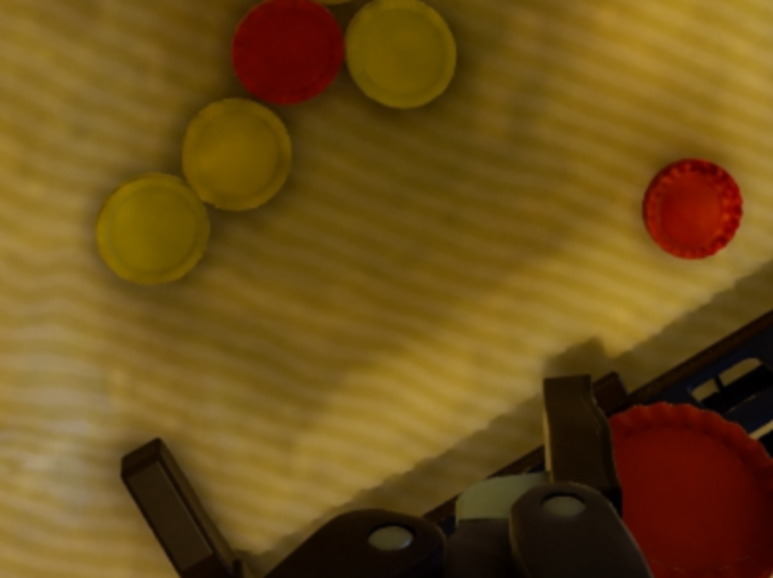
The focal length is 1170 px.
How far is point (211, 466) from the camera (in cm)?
37.0
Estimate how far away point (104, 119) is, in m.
0.330
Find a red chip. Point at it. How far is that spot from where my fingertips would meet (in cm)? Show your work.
Where the fingertips would meet: at (684, 444), depth ≈ 17.1 cm
Red chip: at (678, 210), depth ≈ 36.9 cm
Forward = object depth - fingertip depth = 36.9 - 17.1 = 19.8 cm
Right of the fingertips ≈ 3.3 cm
Down from the fingertips ≈ -3.2 cm
Straight-line distance = √(forward² + right² + down²) = √(19.8² + 3.3² + (-3.2)²) = 20.3 cm
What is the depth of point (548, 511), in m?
0.123
